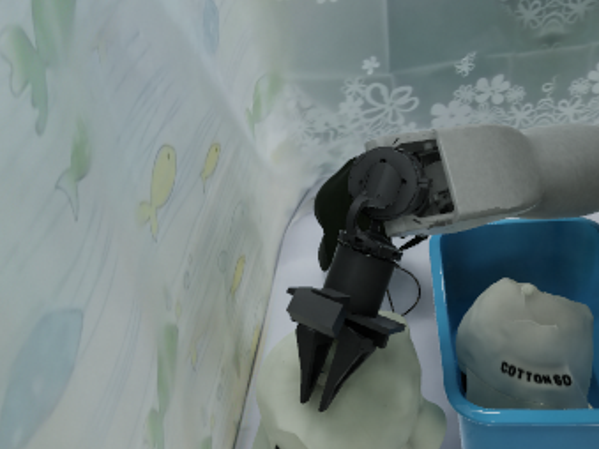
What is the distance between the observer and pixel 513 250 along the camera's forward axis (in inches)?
40.56

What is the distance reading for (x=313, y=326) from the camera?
0.615 metres

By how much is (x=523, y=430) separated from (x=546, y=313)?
0.560ft

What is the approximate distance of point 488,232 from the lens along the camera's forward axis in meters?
1.017

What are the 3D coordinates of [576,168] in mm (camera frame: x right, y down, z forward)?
(284, -57, 771)

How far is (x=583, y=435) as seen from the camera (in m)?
0.784

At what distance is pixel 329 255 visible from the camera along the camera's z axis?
41.72 inches

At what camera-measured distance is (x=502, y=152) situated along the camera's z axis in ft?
2.362

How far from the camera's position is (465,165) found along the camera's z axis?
2.287 feet

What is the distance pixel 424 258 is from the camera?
4.104 feet

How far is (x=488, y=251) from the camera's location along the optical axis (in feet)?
3.395

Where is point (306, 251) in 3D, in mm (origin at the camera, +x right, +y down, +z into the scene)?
(12, 48, 1309)

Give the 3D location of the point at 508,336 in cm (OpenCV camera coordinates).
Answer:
(24.8, 13.3, 89.5)
